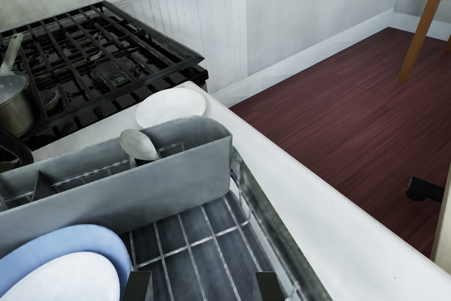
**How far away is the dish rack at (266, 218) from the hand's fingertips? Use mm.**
about 197 mm

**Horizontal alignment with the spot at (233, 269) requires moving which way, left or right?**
right

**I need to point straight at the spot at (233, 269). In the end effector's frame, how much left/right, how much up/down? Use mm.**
right 39 mm, down 162 mm

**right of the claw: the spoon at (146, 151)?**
no

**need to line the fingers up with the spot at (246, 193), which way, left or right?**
right

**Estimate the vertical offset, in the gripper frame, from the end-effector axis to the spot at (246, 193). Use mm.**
down 88 mm

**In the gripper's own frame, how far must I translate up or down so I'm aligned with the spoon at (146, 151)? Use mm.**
down 34 mm

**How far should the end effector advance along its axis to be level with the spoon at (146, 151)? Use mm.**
about 206 mm

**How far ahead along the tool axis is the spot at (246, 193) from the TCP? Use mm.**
about 209 mm

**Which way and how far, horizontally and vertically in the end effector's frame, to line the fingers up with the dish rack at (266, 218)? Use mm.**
right 68 mm, down 88 mm

